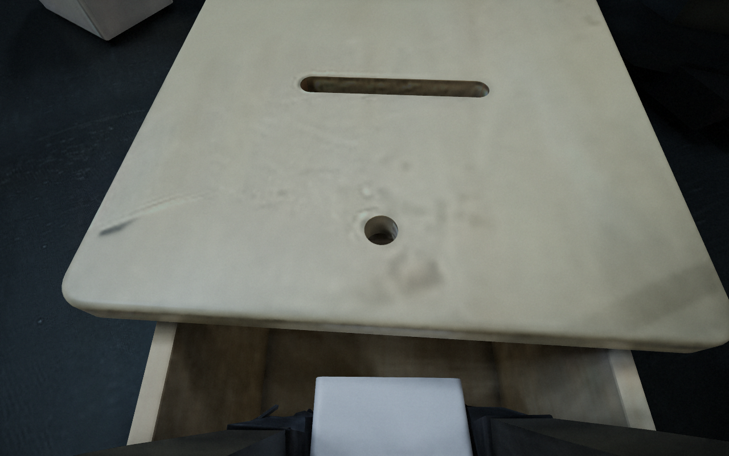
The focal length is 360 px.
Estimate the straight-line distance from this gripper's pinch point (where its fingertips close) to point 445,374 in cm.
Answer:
6.3

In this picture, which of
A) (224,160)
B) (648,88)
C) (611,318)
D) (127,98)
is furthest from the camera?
(127,98)

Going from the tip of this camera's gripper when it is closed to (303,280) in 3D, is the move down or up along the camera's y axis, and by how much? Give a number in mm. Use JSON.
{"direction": "up", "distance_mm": 43}

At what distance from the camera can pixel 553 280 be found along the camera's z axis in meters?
0.081

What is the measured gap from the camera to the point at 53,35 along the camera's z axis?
0.316m

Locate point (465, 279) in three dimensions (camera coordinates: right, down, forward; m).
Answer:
(0.023, 0.012, 0.082)

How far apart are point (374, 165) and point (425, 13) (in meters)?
0.074

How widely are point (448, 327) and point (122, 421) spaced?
0.171 m

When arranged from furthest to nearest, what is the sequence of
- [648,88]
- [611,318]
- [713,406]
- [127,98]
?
[127,98] → [648,88] → [713,406] → [611,318]

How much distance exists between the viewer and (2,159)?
24.6 centimetres

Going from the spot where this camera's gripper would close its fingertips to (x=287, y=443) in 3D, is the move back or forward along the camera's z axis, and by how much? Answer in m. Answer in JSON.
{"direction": "back", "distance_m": 0.028}

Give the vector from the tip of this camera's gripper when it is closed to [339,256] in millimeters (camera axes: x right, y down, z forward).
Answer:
(-12, -49, -19)

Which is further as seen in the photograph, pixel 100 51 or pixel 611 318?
pixel 100 51

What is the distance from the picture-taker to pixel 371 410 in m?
0.085

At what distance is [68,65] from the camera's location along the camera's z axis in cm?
29.5

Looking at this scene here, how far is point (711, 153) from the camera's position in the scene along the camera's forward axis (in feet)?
0.785

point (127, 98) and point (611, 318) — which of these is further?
point (127, 98)

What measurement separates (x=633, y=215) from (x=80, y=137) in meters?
0.320

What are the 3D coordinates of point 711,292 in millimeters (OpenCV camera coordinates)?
(76, 14, 79)

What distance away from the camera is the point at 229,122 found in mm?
107

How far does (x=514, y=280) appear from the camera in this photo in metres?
0.081

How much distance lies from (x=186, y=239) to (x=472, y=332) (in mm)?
70

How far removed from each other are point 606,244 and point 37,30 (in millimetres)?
456

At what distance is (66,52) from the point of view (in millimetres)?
304

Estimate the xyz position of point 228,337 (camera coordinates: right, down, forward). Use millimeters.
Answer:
(-45, 36, 120)

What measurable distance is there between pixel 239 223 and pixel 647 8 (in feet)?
1.033
